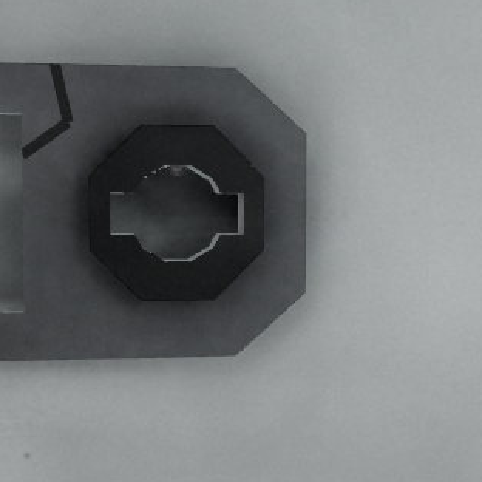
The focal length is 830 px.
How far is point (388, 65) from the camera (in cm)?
23.3
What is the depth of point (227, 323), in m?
0.208
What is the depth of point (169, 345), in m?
0.206
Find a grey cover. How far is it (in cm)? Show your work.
Position in the image: (76, 260)
Edge pixels: (16, 63), (16, 361)
Size in the image = 361 − 63 = 298 px
Real size ≈ 7.2 cm
Depth = focal length × real size / size in the image = 830 × 7.2 / 298 = 20.1 cm
